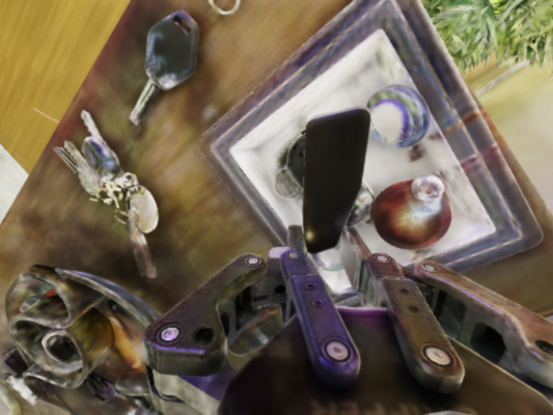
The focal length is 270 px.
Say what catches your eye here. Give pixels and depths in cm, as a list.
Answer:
- bluish-purple ring [391,109]: 14.8 cm
- black tapered slab [328,197]: 14.6 cm
- dark grey car key [167,43]: 17.2 cm
- reddish-brown sphere [425,213]: 15.8 cm

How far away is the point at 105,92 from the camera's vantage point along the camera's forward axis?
8.31 inches

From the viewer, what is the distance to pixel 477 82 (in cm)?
71.3

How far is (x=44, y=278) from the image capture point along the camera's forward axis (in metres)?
0.24

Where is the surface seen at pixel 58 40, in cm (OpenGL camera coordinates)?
(-82.3, 62.7, -100.5)

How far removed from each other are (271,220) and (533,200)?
6.43 inches

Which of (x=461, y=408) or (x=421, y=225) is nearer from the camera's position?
(x=461, y=408)

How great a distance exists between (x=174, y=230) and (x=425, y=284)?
20.6 cm

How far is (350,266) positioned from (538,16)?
51.3 centimetres

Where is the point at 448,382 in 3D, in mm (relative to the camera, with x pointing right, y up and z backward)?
(41, -41, -66)

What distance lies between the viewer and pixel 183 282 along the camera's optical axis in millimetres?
274

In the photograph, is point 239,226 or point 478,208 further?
point 239,226

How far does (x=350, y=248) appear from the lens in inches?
5.78

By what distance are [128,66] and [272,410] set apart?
23.0cm

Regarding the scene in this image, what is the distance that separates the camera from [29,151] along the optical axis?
4.126 ft

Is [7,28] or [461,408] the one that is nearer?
[461,408]

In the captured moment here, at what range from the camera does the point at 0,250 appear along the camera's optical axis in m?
0.33

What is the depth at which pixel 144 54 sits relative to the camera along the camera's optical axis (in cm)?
19.2
